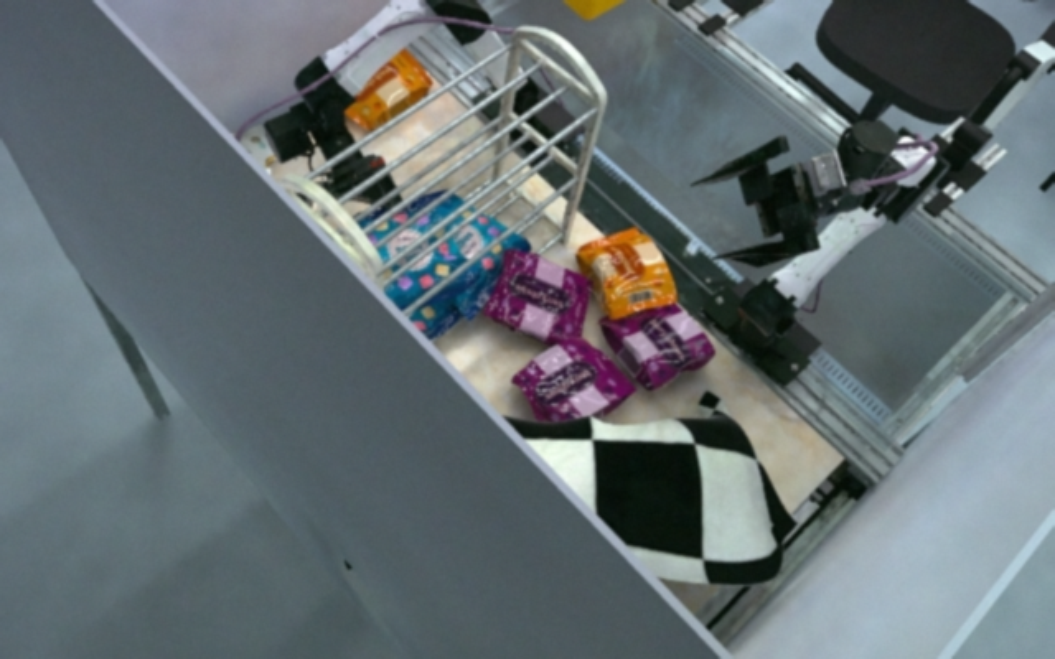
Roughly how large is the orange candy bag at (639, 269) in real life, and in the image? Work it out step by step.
True span: about 12.9 cm
Endpoints: (593, 284), (665, 262)
Span in pixels = sqrt((665 - 593)^2 + (284 - 262)^2) = 75 px
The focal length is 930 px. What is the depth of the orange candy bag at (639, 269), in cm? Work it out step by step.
Depth = focal length * true span / span in pixels = 930 * 12.9 / 75 = 160.0 cm
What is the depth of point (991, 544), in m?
0.557
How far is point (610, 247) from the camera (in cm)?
164.2
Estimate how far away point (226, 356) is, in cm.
101.2
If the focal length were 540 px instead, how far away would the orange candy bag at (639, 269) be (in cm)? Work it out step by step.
Depth = focal length * true span / span in pixels = 540 * 12.9 / 75 = 92.9 cm
